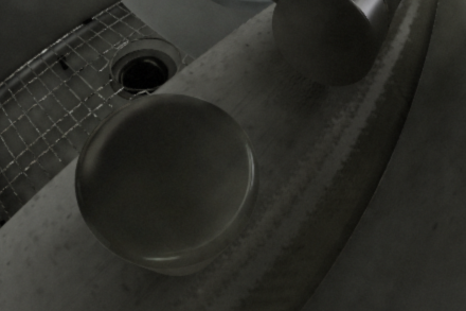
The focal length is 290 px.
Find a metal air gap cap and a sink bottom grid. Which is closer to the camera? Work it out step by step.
Metal air gap cap: pixel (189, 179), depth: about 5.9 cm
Sink bottom grid: pixel (88, 20), depth: about 50.9 cm
Comparison: 5.9 < 50.9
Closer to the camera: metal air gap cap
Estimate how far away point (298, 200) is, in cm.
12.6
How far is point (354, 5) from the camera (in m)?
0.079
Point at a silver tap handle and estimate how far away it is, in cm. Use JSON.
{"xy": [323, 14], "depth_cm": 9.0}
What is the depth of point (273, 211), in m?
0.124
